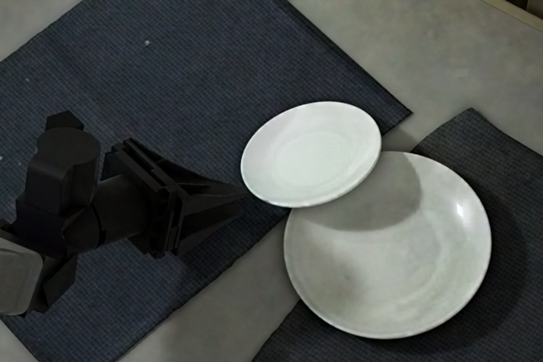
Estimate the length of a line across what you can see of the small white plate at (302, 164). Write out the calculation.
Physical size ≈ 13.9 cm
Opposite edges: (242, 177), (380, 131)
Size in the image = √((380 - 242)² + (177 - 131)²) = 145 px
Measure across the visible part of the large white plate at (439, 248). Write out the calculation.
Physical size ≈ 19.4 cm
Opposite edges: (306, 304), (477, 195)
Size in the image = √((477 - 306)² + (304 - 195)²) = 203 px
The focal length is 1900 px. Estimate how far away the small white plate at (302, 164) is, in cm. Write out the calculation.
Depth = focal length · physical size / size in the image = 1900 · 13.9 / 145 = 182.1 cm
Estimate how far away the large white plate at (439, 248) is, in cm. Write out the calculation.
Depth = focal length · physical size / size in the image = 1900 · 19.4 / 203 = 181.6 cm
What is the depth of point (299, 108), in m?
1.881
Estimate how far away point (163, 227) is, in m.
1.738
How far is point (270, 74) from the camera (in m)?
1.909
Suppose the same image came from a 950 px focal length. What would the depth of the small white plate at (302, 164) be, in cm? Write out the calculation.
Depth = focal length · physical size / size in the image = 950 · 13.9 / 145 = 91.1 cm
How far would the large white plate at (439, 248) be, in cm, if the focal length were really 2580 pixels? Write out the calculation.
Depth = focal length · physical size / size in the image = 2580 · 19.4 / 203 = 246.6 cm
